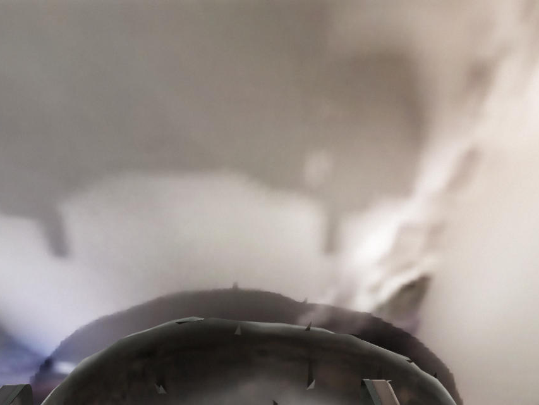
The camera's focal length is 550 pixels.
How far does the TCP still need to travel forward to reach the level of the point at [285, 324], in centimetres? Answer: 5.2 cm forward.
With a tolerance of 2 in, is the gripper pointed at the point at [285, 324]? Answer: Yes
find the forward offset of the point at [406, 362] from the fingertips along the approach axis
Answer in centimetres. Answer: 5.2 cm more.
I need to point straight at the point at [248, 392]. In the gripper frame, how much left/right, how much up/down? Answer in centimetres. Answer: The sideways and vertical offset from the gripper's axis to the point at [248, 392] is 1.4 cm to the right and 1.4 cm down.
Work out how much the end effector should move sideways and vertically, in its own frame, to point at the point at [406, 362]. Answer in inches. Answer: Move the gripper 3.0 in to the right and 0.7 in down.
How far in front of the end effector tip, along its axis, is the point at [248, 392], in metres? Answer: 0.024 m along the approach axis.
